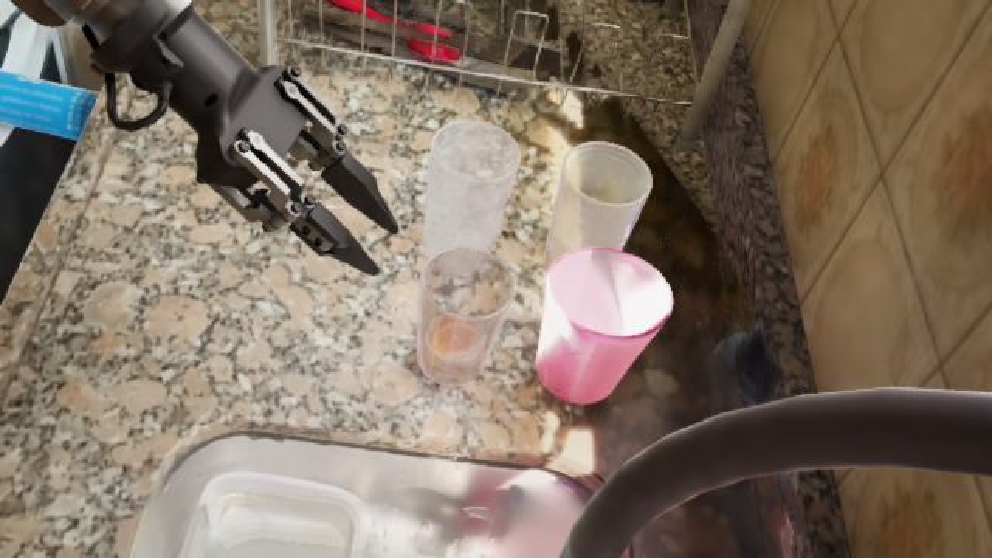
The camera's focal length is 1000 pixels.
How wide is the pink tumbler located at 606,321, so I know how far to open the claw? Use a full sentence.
The width of the pink tumbler located at 606,321 is 81 millimetres.
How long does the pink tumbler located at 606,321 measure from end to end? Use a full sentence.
Measured end to end, the pink tumbler located at 606,321 is approximately 117 millimetres.
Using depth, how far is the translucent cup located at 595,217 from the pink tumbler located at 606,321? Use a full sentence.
As the crow flies, the translucent cup located at 595,217 to the pink tumbler located at 606,321 is 81 millimetres.
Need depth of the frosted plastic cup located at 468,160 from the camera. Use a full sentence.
The frosted plastic cup located at 468,160 sits 782 millimetres from the camera.
